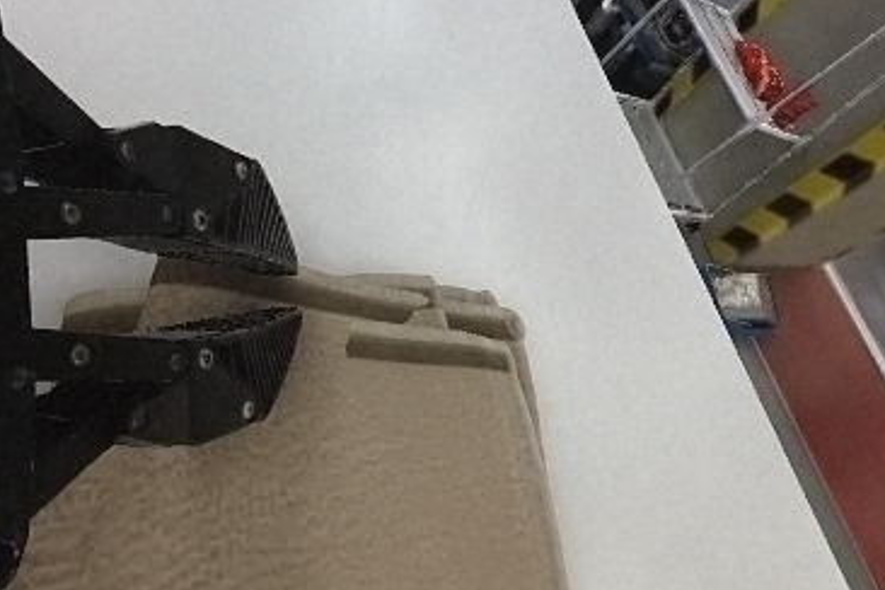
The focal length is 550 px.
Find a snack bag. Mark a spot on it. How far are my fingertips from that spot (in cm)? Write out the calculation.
Where the fingertips would meet: pixel (283, 292), depth ~ 20.1 cm
Snack bag: pixel (767, 90), depth ~ 161.7 cm
Ahead = object depth - fingertip depth = 161.7 - 20.1 = 141.6 cm
Right of the fingertips ~ 96.4 cm
Down from the fingertips ~ -69.3 cm
Straight-line distance = sqrt(ahead**2 + right**2 + down**2) = sqrt(141.6**2 + 96.4**2 + (-69.3)**2) = 184.8 cm
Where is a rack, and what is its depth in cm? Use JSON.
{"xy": [709, 20], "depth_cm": 168.4}
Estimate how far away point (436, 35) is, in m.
0.36
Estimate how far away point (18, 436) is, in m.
0.07
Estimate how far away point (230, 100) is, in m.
0.26
